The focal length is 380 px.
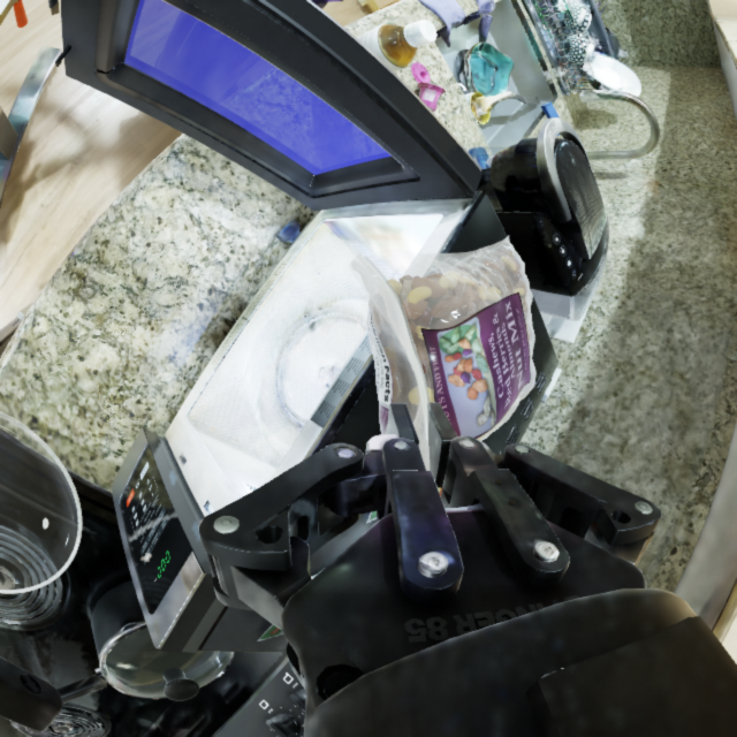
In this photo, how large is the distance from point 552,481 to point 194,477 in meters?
0.340

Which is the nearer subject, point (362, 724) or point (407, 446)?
point (362, 724)

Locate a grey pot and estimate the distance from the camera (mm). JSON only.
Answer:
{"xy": [108, 616], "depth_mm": 333}

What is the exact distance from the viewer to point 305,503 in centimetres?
9.4

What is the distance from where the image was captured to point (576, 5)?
64.3 cm

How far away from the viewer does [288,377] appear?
1.662 ft

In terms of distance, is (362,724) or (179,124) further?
(179,124)

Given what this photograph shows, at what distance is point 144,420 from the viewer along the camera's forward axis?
43.5 centimetres

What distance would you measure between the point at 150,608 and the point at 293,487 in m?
0.280

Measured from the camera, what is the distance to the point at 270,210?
1.548ft

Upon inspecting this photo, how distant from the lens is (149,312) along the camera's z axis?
0.408m

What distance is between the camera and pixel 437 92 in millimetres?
534

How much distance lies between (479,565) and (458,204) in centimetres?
31.1

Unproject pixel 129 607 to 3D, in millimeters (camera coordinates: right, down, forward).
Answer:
(-305, 305, 348)

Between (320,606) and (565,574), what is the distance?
0.178 feet

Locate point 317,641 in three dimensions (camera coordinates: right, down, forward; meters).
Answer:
(-0.009, 0.048, 0.054)

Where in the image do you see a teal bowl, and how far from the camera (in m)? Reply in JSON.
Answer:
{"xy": [496, 77], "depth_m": 0.832}

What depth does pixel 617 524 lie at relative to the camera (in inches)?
3.18

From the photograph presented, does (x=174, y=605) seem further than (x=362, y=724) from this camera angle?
Yes

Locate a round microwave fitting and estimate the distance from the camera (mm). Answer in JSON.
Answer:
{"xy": [306, 319], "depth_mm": 481}
